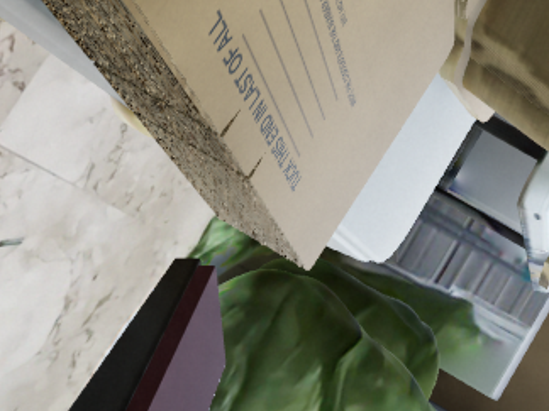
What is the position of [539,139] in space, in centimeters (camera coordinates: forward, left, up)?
(51.3, -12.3, 3.1)

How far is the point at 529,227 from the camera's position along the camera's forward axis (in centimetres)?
166.5

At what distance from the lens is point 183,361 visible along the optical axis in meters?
0.185

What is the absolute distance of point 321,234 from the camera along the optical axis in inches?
15.64

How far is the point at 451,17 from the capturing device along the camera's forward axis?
40.0 cm

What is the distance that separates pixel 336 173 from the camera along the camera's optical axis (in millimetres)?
375

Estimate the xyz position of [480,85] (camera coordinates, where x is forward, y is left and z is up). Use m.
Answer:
(0.523, -0.097, 0.057)

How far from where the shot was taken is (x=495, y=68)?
19.98 inches

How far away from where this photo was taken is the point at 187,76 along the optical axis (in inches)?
9.52

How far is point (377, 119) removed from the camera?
1.258ft

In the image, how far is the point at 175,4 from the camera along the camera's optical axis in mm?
221

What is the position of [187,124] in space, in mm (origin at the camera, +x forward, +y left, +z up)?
(287, 21, 20)
